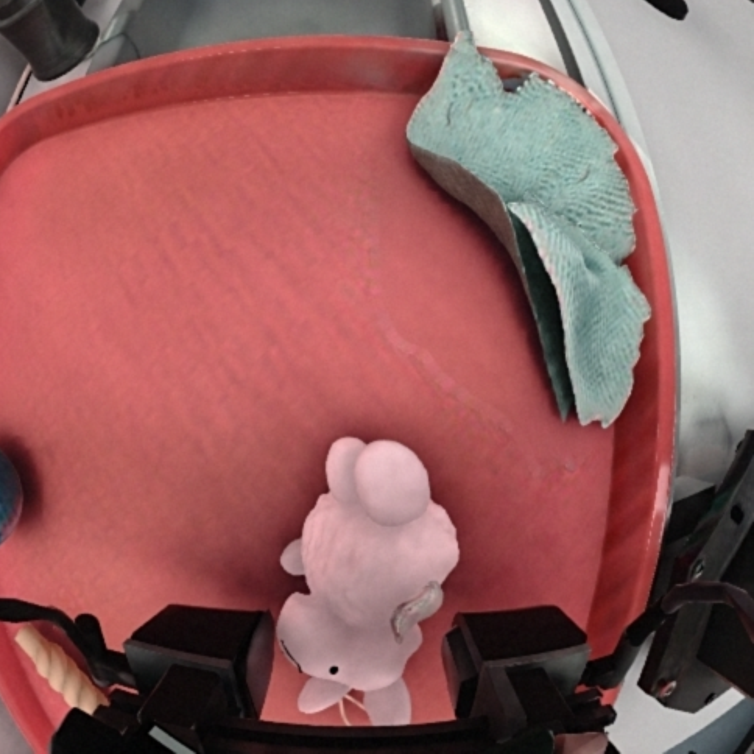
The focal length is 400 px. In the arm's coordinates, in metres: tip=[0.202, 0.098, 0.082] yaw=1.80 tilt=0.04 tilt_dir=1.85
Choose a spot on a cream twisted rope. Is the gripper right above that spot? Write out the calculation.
Cream twisted rope: pixel (50, 656)
Going straight down, the gripper lands at: (353, 595)
Error right in the image ≈ -0.125 m
Error up in the image ≈ -0.047 m
Image right, in the arm's axes = (cos(yaw), sin(yaw)) = (cos(1.80), sin(1.80)) = (-0.227, 0.974)
Image up, in the arm's axes = (-sin(yaw), cos(yaw)) = (-0.974, -0.227)
Move = error right * image right + error up * image up = -0.125 * (-0.227, 0.974) + (-0.047) * (-0.974, -0.227) = (0.074, -0.111) m
Goal = tip + move = (0.202, 0.098) + (0.074, -0.111) = (0.276, -0.013) m
Distance to move = sqrt(0.074^2 + (-0.111)^2) = 0.133 m
Lined up (within 0.02 m)? 0.133 >= 0.02, so no
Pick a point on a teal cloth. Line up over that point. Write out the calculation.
Teal cloth: pixel (581, 212)
Going straight down, the gripper lands at: (353, 595)
Error right in the image ≈ 0.080 m
Error up in the image ≈ 0.128 m
Image right, in the arm's axes = (cos(yaw), sin(yaw)) = (cos(1.80), sin(1.80)) = (-0.227, 0.974)
Image up, in the arm's axes = (-sin(yaw), cos(yaw)) = (-0.974, -0.227)
Move = error right * image right + error up * image up = 0.080 * (-0.227, 0.974) + 0.128 * (-0.974, -0.227) = (-0.143, 0.049) m
Goal = tip + move = (0.202, 0.098) + (-0.143, 0.049) = (0.059, 0.147) m
Distance to move = sqrt((-0.143)^2 + 0.049^2) = 0.151 m
Already lined up (within 0.02 m)? 0.151 >= 0.02, so no
